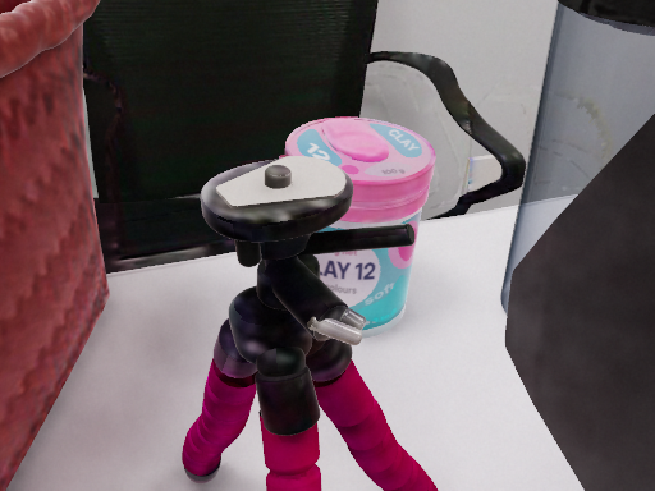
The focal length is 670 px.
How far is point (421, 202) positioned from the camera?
321 mm

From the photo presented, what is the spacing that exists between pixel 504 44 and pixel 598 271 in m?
1.297

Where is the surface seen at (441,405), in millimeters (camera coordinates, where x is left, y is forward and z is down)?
(-54, 314, 76)

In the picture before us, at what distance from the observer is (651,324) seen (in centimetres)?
5.4

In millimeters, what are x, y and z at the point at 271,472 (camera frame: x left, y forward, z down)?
(14, 171, 58)

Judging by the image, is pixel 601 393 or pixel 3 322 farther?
pixel 3 322

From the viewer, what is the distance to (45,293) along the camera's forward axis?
0.916ft

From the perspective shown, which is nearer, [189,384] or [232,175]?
[232,175]

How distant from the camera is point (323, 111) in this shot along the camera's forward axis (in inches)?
38.52

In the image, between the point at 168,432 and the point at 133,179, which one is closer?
the point at 168,432

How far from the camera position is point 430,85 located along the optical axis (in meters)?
1.249

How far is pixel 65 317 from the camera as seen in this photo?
1.000ft

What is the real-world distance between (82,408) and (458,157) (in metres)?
1.160

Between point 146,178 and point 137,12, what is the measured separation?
22.5 cm

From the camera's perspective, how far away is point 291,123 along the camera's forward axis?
975mm

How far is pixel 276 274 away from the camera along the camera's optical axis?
156mm

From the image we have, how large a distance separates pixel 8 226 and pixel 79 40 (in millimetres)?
89
